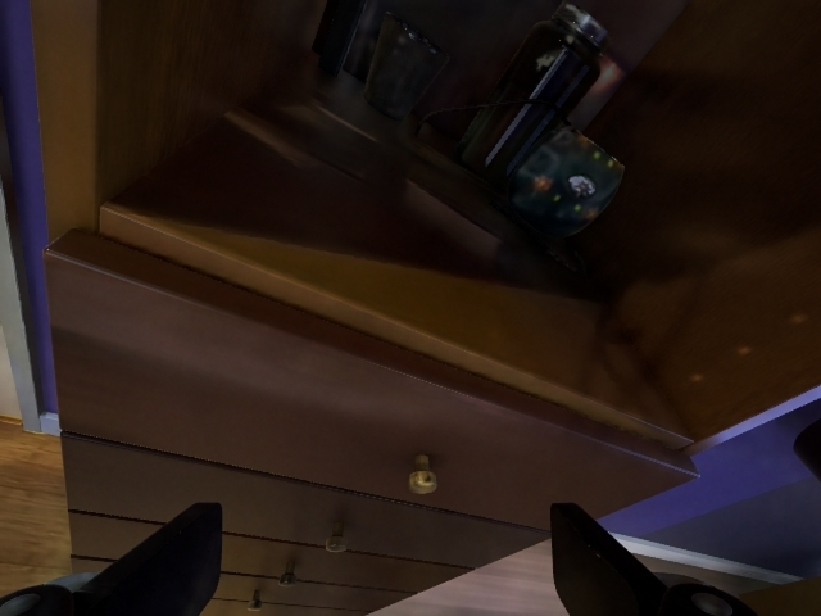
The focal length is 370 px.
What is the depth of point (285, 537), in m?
0.296
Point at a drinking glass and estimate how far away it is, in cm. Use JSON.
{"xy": [393, 64], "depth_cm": 35.1}
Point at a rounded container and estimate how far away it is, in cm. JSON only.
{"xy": [562, 189], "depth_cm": 34.5}
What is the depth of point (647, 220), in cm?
33.9
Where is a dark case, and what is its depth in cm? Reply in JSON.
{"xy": [332, 63], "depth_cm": 37.9}
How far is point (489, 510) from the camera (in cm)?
26.6
